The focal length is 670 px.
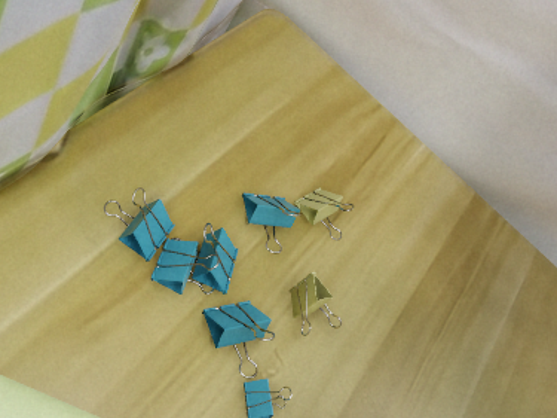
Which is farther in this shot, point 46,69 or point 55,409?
point 46,69

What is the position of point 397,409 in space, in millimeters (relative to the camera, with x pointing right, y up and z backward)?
(94, -163, -582)

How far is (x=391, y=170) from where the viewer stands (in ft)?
2.444

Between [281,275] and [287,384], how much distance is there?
94mm

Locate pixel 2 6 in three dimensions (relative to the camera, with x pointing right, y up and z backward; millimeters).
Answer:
(-127, 93, -290)

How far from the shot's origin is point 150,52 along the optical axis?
23.48 inches

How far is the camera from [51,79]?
40.9 cm

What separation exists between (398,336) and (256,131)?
0.232 meters

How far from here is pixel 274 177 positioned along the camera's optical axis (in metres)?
0.648

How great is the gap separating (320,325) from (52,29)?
341mm

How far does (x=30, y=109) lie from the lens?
41.8 cm

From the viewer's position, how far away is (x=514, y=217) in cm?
84.7

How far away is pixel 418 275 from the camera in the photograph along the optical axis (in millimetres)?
679

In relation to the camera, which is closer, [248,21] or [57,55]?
[57,55]

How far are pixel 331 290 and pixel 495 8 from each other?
1.152ft

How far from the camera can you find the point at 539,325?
732 millimetres

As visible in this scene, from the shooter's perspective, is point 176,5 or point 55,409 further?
point 176,5

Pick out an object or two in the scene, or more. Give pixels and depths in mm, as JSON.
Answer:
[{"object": "small blue binder clip", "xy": [253, 394], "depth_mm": 510}]
